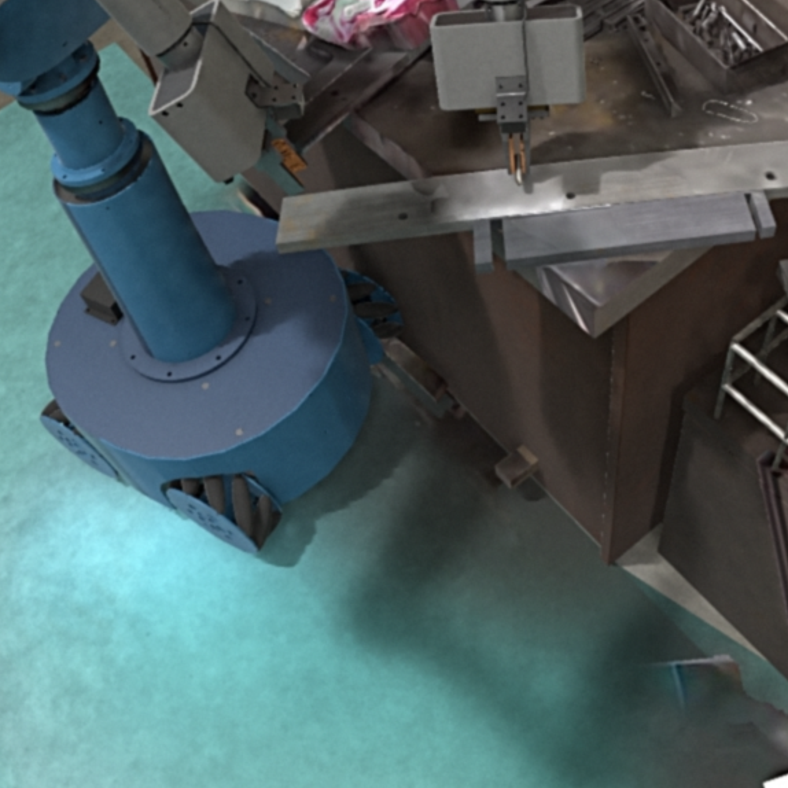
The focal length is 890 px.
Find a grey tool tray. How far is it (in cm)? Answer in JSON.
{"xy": [766, 59], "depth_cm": 92.0}
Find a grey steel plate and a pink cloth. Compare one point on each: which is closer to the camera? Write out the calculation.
Grey steel plate: pixel (611, 223), depth ≈ 82.7 cm
Pink cloth: pixel (375, 7), depth ≈ 103.5 cm
Compare the depths: 82.7 < 103.5
Closer to the camera: grey steel plate
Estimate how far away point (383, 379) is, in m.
1.692
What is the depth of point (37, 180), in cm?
225.7
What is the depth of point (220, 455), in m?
1.330
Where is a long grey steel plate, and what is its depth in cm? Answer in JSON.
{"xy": [540, 190], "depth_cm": 86.7}
